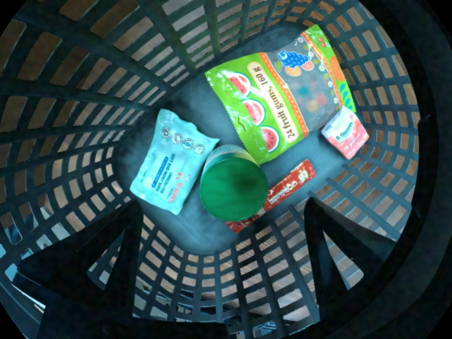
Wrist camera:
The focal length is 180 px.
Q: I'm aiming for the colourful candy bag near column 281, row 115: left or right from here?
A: Right
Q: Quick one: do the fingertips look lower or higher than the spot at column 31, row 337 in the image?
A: Higher
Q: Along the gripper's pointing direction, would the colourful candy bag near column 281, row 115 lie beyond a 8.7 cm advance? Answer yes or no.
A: Yes
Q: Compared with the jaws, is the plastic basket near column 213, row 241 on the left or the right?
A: Left
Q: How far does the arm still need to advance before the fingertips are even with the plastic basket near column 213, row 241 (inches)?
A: 4.0 in
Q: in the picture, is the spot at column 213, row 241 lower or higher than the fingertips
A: Lower
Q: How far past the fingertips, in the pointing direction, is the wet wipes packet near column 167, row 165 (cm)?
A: 11.2 cm
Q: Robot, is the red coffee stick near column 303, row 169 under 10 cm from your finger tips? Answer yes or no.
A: No
